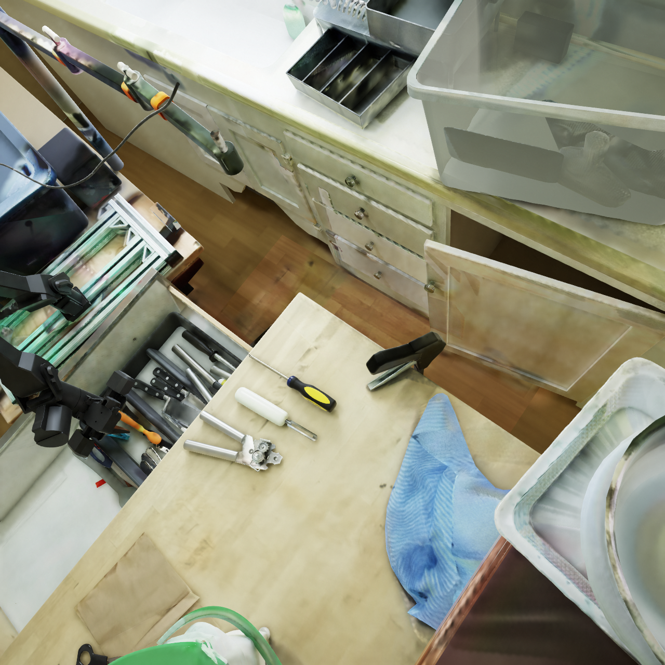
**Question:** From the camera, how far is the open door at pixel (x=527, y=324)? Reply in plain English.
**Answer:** The depth is 1.185 metres.

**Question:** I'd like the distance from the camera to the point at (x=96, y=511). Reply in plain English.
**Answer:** It's 1.070 metres away.

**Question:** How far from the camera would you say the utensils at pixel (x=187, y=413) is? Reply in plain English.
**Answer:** 1.077 metres, roughly.

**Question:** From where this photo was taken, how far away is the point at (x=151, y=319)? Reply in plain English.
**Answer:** It's 1.143 metres away.

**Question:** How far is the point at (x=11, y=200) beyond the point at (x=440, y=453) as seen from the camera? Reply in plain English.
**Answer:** Something like 0.315 metres.

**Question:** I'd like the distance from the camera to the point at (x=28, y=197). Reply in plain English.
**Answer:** About 1.093 metres.

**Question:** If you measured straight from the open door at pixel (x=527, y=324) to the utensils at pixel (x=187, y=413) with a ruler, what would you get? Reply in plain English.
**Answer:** Looks like 0.842 metres.

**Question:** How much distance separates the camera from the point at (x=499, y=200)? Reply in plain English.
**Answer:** Somewhere near 0.911 metres.

